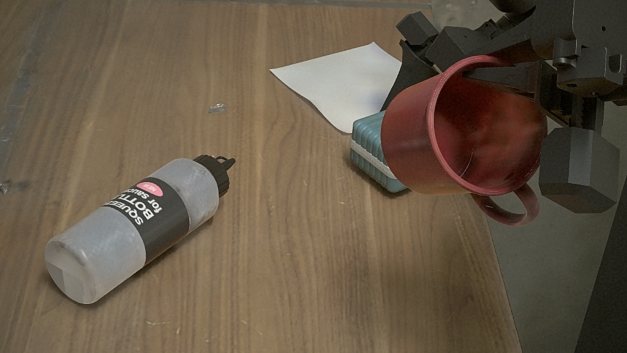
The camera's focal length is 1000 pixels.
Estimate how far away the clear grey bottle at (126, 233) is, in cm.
85.9
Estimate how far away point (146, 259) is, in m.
0.83
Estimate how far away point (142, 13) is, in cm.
124.6
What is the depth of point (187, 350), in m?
0.78
